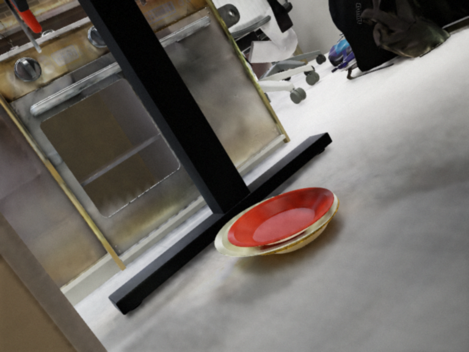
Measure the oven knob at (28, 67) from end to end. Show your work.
Real size ≈ 4.9 cm
Endpoints: (28, 58), (28, 80)
Size in the image = 80 - 58 = 22 px
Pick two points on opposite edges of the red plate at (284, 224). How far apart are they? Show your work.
Real size ≈ 17.8 cm
Endpoints: (228, 240), (333, 195)
Size in the image = √((333 - 228)² + (240 - 195)²) = 114 px
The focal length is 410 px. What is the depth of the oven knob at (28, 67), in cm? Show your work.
Distance from the camera = focal length · real size / size in the image = 410 · 4.9 / 22 = 91.3 cm
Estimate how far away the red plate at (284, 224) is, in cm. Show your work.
Distance from the camera = focal length · real size / size in the image = 410 · 17.8 / 114 = 64.0 cm
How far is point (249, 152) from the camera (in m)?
1.23
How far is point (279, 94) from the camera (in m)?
2.63
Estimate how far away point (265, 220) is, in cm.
71.0
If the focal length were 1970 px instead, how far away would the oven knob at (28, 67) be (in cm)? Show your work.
Distance from the camera = focal length · real size / size in the image = 1970 · 4.9 / 22 = 438.8 cm
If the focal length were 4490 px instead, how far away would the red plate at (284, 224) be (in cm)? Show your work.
Distance from the camera = focal length · real size / size in the image = 4490 · 17.8 / 114 = 701.1 cm
